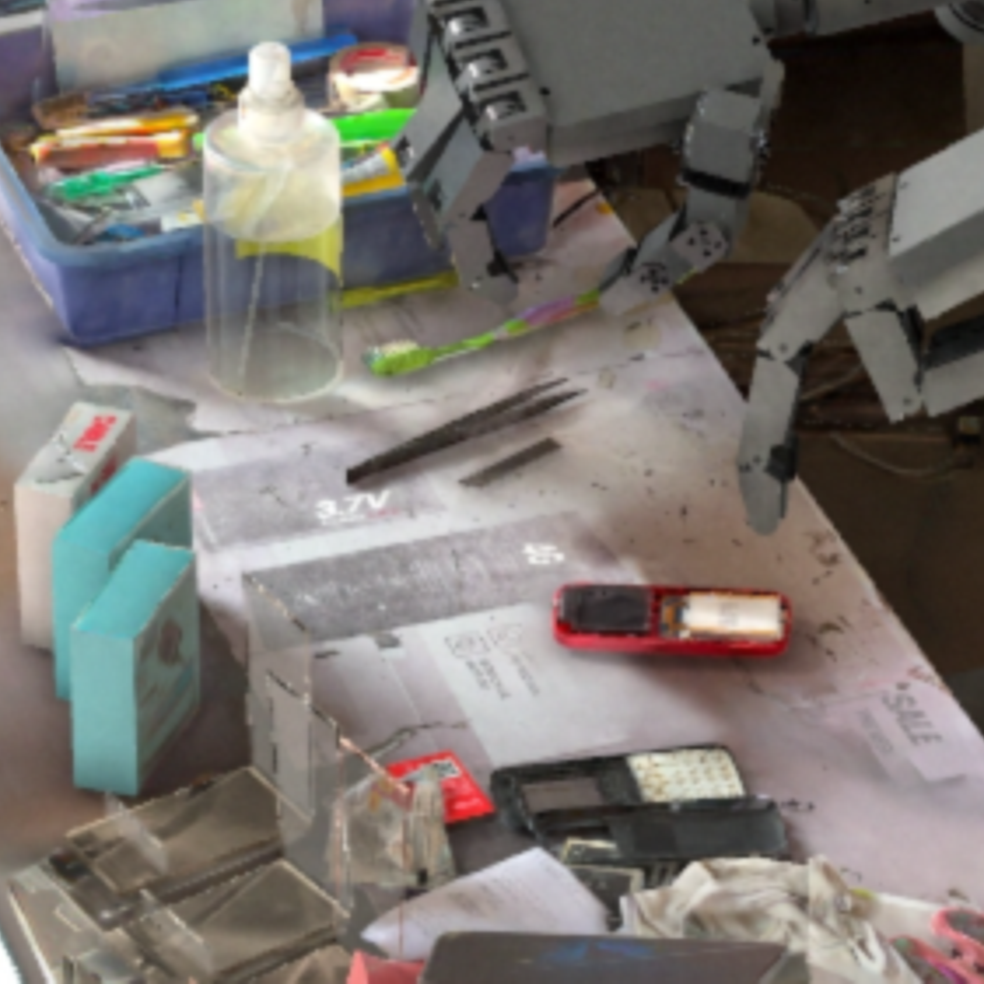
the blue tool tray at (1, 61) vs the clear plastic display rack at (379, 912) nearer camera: the clear plastic display rack
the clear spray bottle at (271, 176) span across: 0.07 m
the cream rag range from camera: 3.00 m
